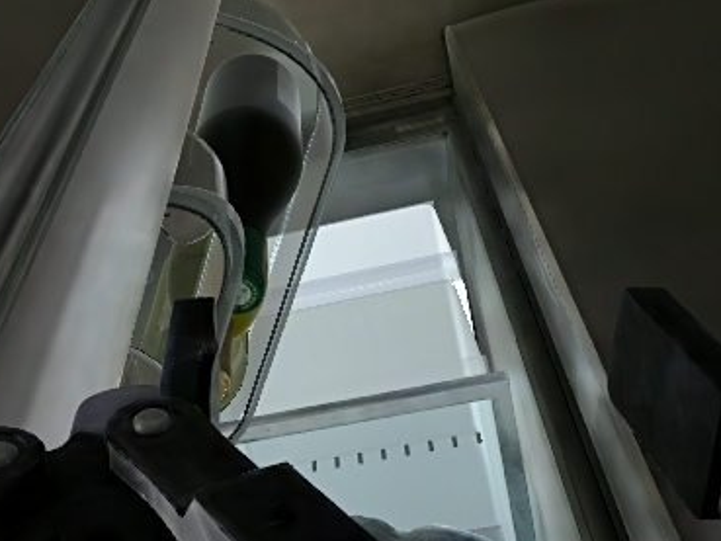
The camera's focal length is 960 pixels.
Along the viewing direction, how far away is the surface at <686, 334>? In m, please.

0.149m

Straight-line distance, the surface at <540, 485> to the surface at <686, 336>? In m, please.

0.718m

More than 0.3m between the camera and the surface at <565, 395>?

yes

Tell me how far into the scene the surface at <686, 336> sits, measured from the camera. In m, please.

0.148m

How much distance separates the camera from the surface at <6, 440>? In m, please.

0.112m

